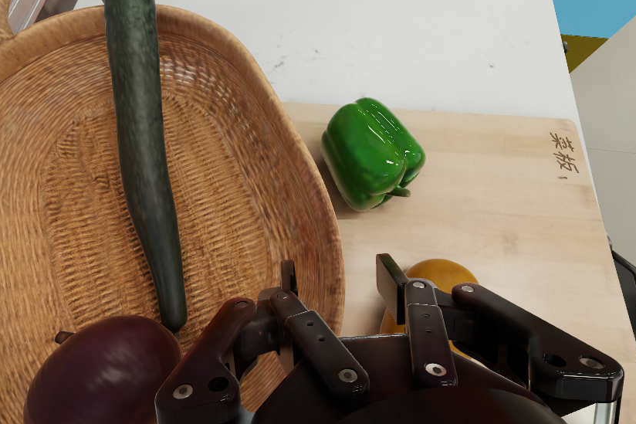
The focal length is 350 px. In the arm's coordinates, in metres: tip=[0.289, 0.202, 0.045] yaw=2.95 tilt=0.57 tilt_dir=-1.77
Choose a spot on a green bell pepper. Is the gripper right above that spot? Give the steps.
Green bell pepper: at (381, 166)
Going straight down, the gripper lands at: (330, 277)
Error right in the picture ≈ 0.048 m
Error up in the picture ≈ 0.078 m
Picture right, in the arm's axes = (cos(yaw), sin(yaw)) = (cos(2.95), sin(2.95)) = (-0.982, 0.190)
Picture up, in the arm's axes = (-sin(yaw), cos(yaw)) = (-0.190, -0.982)
Move = error right * picture right + error up * picture up = 0.048 * (-0.982, 0.190) + 0.078 * (-0.190, -0.982) = (-0.062, -0.067) m
Target = tip + move = (0.289, 0.202) + (-0.062, -0.067) = (0.227, 0.135) m
Distance to move = sqrt((-0.062)^2 + (-0.067)^2) = 0.091 m
Lined up (within 0.02 m)? 0.091 >= 0.02, so no
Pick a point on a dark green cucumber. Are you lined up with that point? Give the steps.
Dark green cucumber: at (141, 88)
Going straight down, the gripper lands at: (330, 277)
Error right in the picture ≈ -0.130 m
Error up in the picture ≈ 0.148 m
Picture right, in the arm's axes = (cos(yaw), sin(yaw)) = (cos(2.95), sin(2.95)) = (-0.982, 0.190)
Picture up, in the arm's axes = (-sin(yaw), cos(yaw)) = (-0.190, -0.982)
Move = error right * picture right + error up * picture up = -0.130 * (-0.982, 0.190) + 0.148 * (-0.190, -0.982) = (0.100, -0.170) m
Target = tip + move = (0.289, 0.202) + (0.100, -0.170) = (0.389, 0.032) m
Distance to move = sqrt(0.100^2 + (-0.170)^2) = 0.197 m
Lined up (within 0.02 m)? 0.197 >= 0.02, so no
